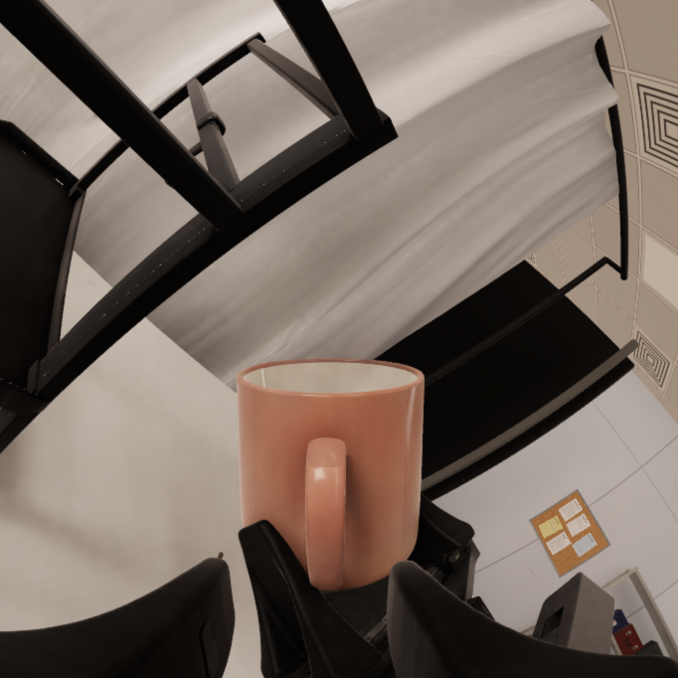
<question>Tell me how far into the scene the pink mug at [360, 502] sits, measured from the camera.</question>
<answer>0.133 m</answer>
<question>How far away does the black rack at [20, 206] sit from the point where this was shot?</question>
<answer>0.208 m</answer>
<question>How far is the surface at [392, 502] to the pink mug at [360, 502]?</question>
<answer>0.015 m</answer>
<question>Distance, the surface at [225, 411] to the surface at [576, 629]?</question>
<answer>0.646 m</answer>
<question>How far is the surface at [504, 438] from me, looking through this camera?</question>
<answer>1.634 m</answer>
